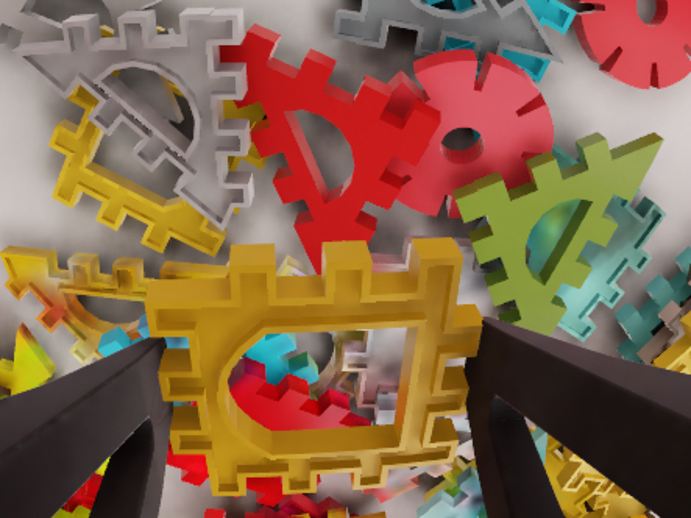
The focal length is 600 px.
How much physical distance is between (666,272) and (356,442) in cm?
12.4

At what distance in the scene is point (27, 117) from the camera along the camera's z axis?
0.136 metres

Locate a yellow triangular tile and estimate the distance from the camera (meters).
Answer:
[53,284], 0.150 meters

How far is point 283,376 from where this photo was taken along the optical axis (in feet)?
0.514

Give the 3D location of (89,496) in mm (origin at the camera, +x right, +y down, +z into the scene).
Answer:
(-75, 72, 156)

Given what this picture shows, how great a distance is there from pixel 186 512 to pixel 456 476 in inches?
3.80

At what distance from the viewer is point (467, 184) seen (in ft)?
0.458

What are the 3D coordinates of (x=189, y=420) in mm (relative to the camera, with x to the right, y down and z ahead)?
(-26, 28, 97)

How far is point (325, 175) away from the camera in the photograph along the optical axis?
0.150m

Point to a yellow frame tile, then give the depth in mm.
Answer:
(248,294), 85 mm

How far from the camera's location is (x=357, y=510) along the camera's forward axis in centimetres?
20.3

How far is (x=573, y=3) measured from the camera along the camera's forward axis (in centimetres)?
13.6

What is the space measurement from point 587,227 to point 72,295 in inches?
5.40

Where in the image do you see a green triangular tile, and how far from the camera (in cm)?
(512, 223), 13.8 cm

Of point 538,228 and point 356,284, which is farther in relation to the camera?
point 538,228

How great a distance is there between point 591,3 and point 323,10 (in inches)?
2.76

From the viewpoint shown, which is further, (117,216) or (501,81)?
(117,216)

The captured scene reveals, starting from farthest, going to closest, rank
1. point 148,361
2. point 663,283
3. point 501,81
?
point 663,283 > point 501,81 > point 148,361

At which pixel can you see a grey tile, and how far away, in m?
(186,50), 0.114 m

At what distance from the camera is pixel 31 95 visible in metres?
0.134

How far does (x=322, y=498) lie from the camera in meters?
0.199

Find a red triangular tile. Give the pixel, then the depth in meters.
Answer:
(333, 212), 0.141 meters
